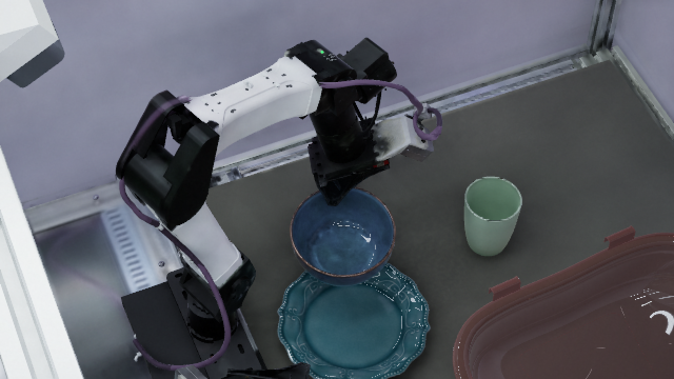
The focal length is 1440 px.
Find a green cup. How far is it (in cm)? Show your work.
Pixel: (487, 199)
Endpoints: (493, 176), (493, 255)
Apparent span = 255 - 176 = 79 px
True span ~ 11.6 cm
Depth = focal length * true span / apparent span = 1440 * 11.6 / 79 = 211.4 cm
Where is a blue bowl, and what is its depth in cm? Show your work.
Pixel: (361, 239)
Endpoints: (291, 243), (395, 231)
Apparent span = sqrt((395 - 291)**2 + (243 - 231)**2) = 105 px
True span ~ 14.0 cm
Depth = focal length * true span / apparent span = 1440 * 14.0 / 105 = 192.0 cm
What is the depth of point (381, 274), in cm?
202.0
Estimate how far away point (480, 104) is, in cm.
223.7
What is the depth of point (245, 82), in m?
1.670
